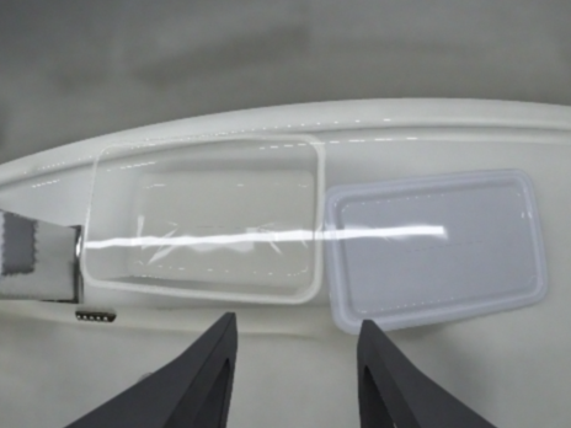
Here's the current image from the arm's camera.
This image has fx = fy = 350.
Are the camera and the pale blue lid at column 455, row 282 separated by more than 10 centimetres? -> Yes
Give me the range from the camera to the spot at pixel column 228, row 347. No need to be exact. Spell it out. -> Nine centimetres
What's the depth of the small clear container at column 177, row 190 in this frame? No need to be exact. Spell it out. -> Twenty-two centimetres
